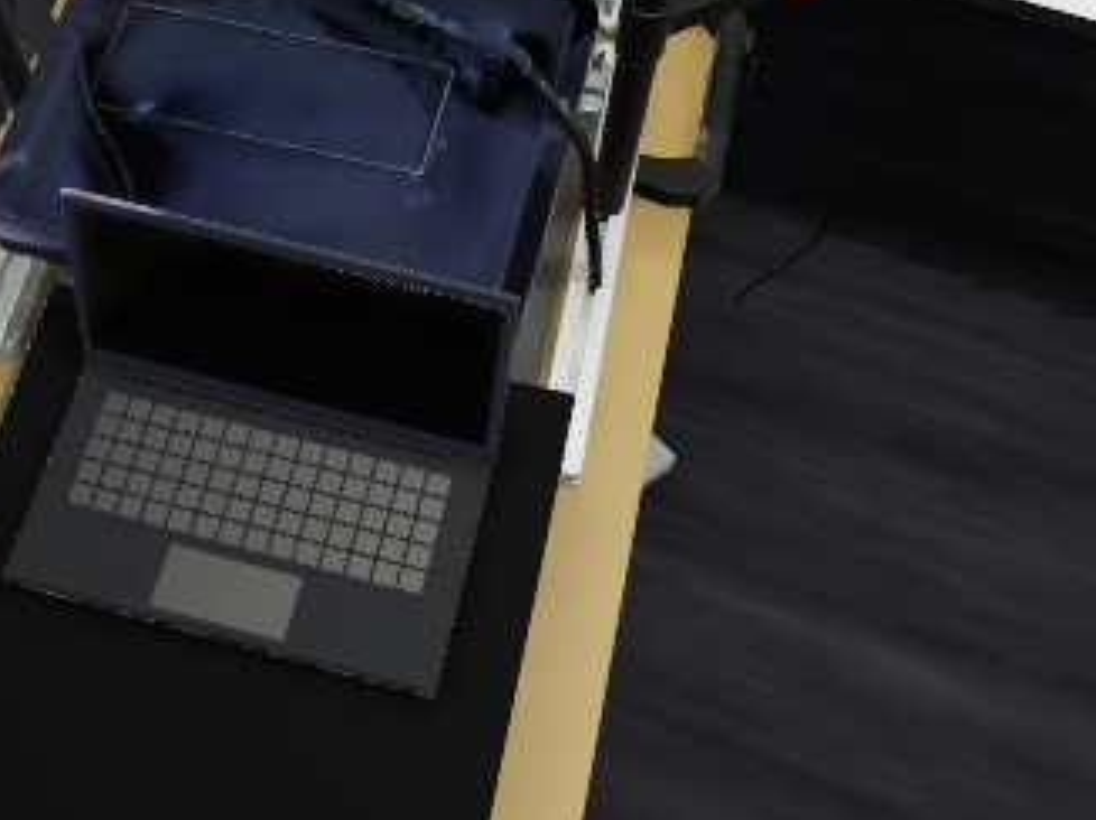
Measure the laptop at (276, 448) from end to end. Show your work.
Real size ≈ 28.8 cm
Opposite edges: (73, 400), (484, 498)
Size in the image = √((484 - 73)² + (498 - 400)²) = 423 px
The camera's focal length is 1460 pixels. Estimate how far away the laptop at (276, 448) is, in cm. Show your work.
Depth = focal length · real size / size in the image = 1460 · 28.8 / 423 = 99.4 cm
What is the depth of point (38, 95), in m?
1.08
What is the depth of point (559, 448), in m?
0.99
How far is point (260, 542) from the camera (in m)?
0.95
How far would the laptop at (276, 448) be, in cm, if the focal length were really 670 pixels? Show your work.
Depth = focal length · real size / size in the image = 670 · 28.8 / 423 = 45.6 cm
